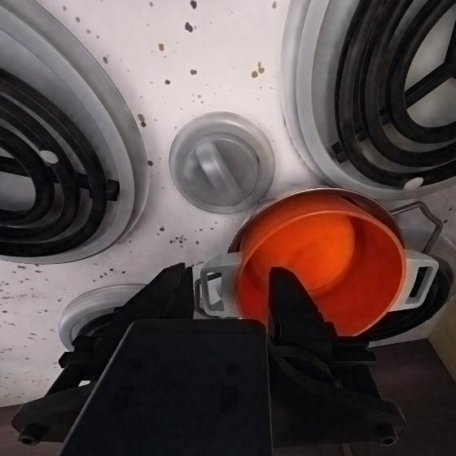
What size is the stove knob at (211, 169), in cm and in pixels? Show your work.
Physical size ≈ 3.6 cm
Opposite edges: (183, 169), (258, 169)
Size in pixels = 258 − 183 = 75 px
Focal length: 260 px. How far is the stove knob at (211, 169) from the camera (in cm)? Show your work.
Distance = focal length × physical size / size in pixels = 260 × 3.6 / 75 = 12.5 cm
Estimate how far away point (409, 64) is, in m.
0.097
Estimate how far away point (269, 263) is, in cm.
16.7
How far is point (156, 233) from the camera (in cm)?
16.1
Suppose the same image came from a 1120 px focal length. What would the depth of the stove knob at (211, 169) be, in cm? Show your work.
Distance = focal length × physical size / size in pixels = 1120 × 3.6 / 75 = 53.8 cm
